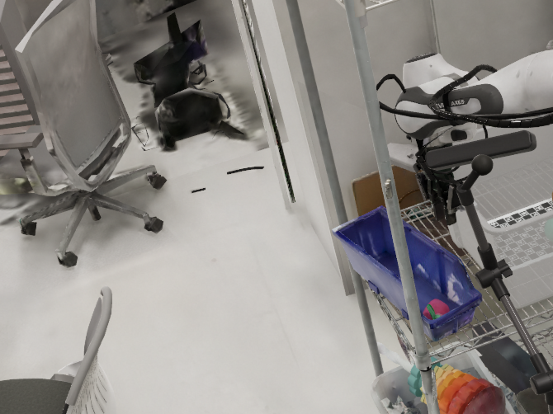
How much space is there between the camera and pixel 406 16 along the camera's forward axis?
112.31 inches

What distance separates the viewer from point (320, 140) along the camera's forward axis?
223.3 cm

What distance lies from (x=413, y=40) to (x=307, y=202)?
92.6 centimetres

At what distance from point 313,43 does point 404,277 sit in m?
1.163

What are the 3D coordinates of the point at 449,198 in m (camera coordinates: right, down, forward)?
(0.349, -0.017, 1.879)

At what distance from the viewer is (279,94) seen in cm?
335.2

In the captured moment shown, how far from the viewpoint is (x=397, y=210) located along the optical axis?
1770mm

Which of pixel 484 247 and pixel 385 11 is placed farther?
pixel 385 11

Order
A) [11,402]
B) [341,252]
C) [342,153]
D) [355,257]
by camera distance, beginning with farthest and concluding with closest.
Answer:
[341,252] → [342,153] → [11,402] → [355,257]

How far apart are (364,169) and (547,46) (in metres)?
0.693

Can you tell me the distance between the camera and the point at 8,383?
8.554 feet

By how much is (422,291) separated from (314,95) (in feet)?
1.698

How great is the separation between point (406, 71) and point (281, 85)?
143.3 centimetres

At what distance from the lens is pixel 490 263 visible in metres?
1.603

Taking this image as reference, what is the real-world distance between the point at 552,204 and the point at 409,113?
0.853m

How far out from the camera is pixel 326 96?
2918 mm

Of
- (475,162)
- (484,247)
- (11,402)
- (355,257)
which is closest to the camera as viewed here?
(475,162)

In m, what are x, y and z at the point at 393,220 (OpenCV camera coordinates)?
(0.223, 0.026, 1.781)

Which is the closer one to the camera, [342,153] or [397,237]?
[397,237]

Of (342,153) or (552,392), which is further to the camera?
(342,153)

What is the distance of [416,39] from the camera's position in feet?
9.513

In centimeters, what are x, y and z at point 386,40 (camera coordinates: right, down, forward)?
(33.9, -51.2, 287.6)

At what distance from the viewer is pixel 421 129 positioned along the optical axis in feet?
5.619
